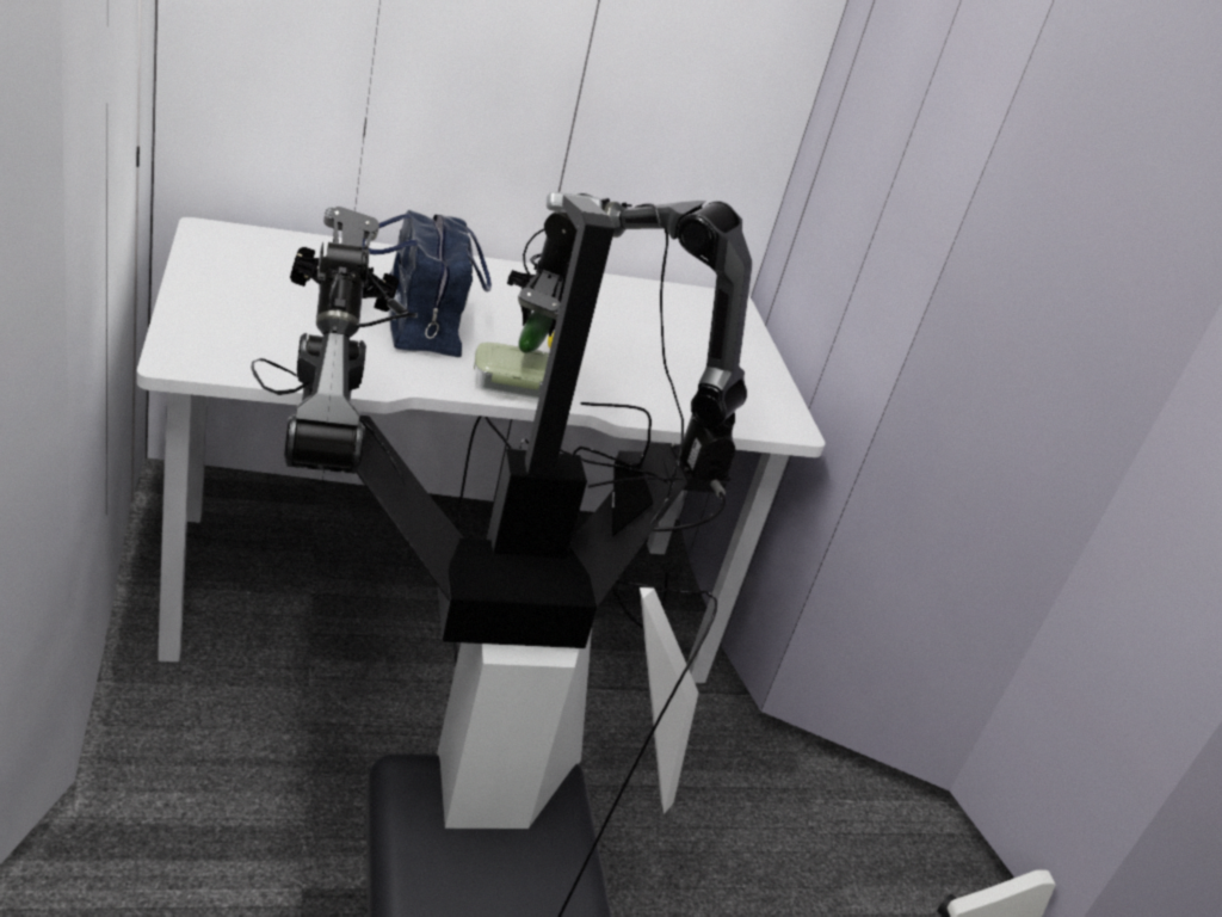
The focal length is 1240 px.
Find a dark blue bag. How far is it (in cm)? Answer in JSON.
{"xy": [443, 297], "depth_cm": 217.7}
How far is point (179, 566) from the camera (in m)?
2.308
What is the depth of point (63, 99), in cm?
146.9
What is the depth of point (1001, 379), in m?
2.115
